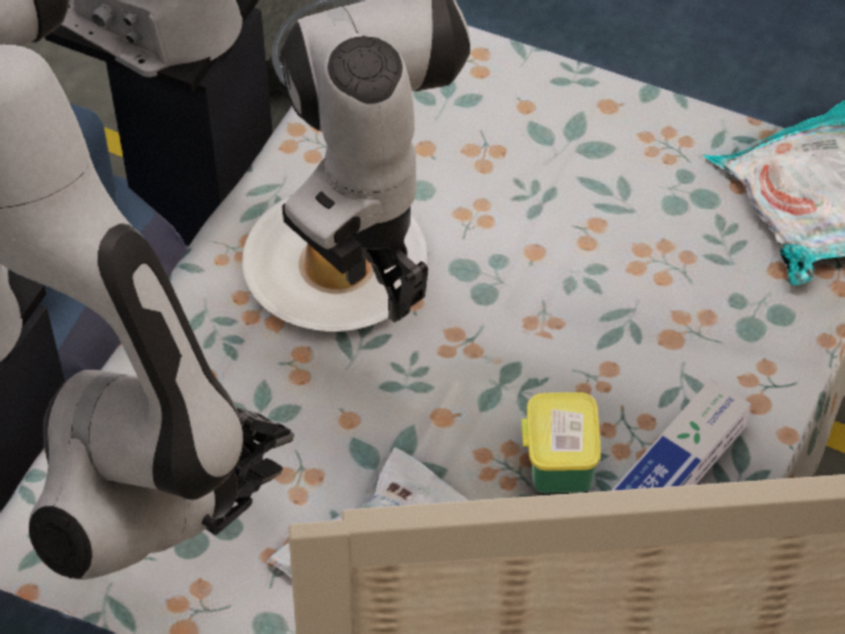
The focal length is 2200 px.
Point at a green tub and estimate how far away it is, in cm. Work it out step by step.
Location: (576, 477)
Edges: (533, 478), (592, 478)
Size in pixels = 592 - 533 = 59 px
Physical size ≈ 6.1 cm
Depth = focal length · physical size / size in pixels = 2200 · 6.1 / 59 = 227.5 cm
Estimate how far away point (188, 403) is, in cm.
186.6
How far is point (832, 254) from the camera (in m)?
2.422
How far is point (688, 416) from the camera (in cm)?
227.3
